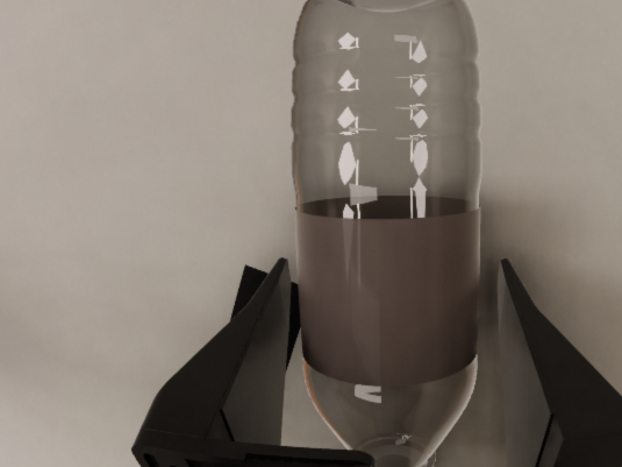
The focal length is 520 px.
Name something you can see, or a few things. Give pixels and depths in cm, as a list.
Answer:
- clear bottle (395, 127): 12.6 cm

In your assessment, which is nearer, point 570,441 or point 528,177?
point 570,441

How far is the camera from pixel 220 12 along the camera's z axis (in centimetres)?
19.0

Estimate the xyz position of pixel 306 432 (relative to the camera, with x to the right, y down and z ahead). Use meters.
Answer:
(-0.004, 0.085, 0.212)

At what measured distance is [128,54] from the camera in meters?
0.202

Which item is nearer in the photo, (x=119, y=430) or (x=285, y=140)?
(x=285, y=140)

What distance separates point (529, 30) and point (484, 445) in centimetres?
16.7

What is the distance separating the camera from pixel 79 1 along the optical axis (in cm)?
20.4

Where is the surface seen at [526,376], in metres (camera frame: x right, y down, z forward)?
(0.059, 0.042, 0.134)

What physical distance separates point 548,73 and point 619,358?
0.117 metres

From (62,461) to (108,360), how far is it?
0.278 feet

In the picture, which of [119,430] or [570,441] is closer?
[570,441]

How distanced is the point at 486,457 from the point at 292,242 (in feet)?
0.396

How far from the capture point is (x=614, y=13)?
156 mm

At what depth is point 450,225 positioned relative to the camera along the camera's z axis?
0.133m

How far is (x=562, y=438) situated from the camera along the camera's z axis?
104 mm

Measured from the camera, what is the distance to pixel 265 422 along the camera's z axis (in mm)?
158

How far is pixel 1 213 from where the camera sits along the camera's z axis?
231 millimetres
